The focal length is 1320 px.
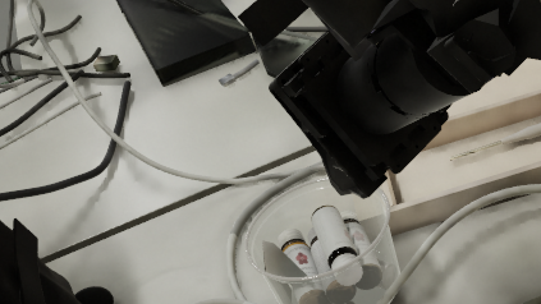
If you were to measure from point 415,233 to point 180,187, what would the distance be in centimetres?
26.2

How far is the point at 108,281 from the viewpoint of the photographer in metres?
1.173

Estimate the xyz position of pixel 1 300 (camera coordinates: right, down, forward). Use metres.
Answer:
(-0.194, 0.108, 0.960)

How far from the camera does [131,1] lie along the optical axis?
1.532 meters

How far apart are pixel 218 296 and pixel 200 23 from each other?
1.391 ft

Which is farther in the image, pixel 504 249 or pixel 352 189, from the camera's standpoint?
pixel 504 249

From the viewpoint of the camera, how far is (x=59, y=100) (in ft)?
4.777

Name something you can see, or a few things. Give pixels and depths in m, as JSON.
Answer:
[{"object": "small bottle", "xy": [330, 234], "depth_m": 1.013}]

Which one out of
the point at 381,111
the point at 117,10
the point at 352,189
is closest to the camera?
the point at 381,111

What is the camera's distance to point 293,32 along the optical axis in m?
1.396

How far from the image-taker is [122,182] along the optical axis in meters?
1.290

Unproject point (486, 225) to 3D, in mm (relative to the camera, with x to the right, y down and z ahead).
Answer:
(175, 60, 1068)

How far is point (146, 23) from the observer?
1.479m

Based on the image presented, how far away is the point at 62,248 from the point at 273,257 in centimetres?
28.0

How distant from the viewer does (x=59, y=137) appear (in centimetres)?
139.4

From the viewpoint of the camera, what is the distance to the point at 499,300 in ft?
3.271

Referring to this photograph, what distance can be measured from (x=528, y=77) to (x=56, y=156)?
0.495m

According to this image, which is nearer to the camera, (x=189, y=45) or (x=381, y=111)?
(x=381, y=111)
